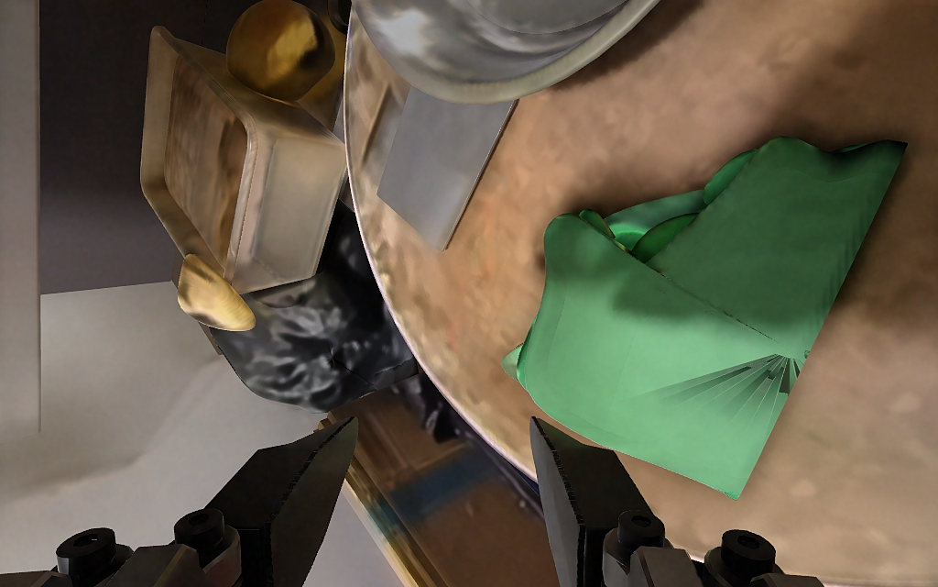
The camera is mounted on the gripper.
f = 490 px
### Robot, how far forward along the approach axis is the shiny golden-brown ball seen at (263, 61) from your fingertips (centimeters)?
Approximately 28.6 centimetres.

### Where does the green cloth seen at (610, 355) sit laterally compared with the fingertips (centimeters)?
6.9 centimetres to the right, more or less.

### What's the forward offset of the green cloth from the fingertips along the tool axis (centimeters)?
Looks like 7.7 centimetres.

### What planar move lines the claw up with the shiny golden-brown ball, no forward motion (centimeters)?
The move is 15.9 centimetres to the left and 18.3 centimetres up.

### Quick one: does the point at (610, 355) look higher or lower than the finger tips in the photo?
In the photo, the point at (610, 355) appears higher than the finger tips.

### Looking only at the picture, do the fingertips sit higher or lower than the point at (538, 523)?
The fingertips are higher in the picture.

